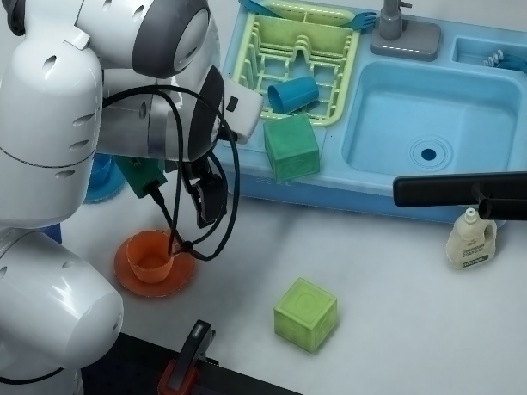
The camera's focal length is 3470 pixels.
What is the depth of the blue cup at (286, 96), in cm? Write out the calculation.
Real size ≈ 6.3 cm
Edges: (269, 101), (318, 89)
Size in pixels = √((318 − 269)² + (101 − 89)²) = 50 px
Depth = focal length × real size / size in pixels = 3470 × 6.3 / 50 = 437.2 cm
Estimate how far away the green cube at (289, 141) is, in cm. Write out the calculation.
Real size ≈ 7.4 cm
Edges: (284, 118), (299, 177)
Size in pixels = √((299 − 284)² + (177 − 118)²) = 61 px
Depth = focal length × real size / size in pixels = 3470 × 7.4 / 61 = 421.0 cm
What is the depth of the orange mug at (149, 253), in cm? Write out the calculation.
Real size ≈ 6.3 cm
Edges: (147, 230), (152, 282)
Size in pixels = √((152 − 147)² + (282 − 230)²) = 52 px
Depth = focal length × real size / size in pixels = 3470 × 6.3 / 52 = 420.4 cm
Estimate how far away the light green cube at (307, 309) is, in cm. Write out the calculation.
Real size ≈ 7.3 cm
Edges: (290, 341), (320, 288)
Size in pixels = √((320 − 290)² + (341 − 288)²) = 61 px
Depth = focal length × real size / size in pixels = 3470 × 7.3 / 61 = 415.3 cm
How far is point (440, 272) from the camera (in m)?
4.17
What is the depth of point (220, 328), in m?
4.13
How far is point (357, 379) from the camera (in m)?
4.08
